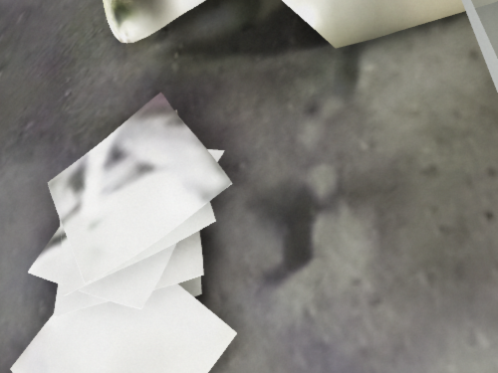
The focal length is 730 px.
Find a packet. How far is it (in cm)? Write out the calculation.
Position in the image: (111, 187)
Edges: (67, 237), (197, 137)
Apparent size = √((197 - 67)² + (237 - 137)²) = 164 px
True size ≈ 4.9 cm
Depth = focal length × true size / apparent size = 730 × 4.9 / 164 = 21.8 cm
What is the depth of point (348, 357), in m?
0.180
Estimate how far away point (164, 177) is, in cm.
21.2
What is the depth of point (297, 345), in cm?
18.8
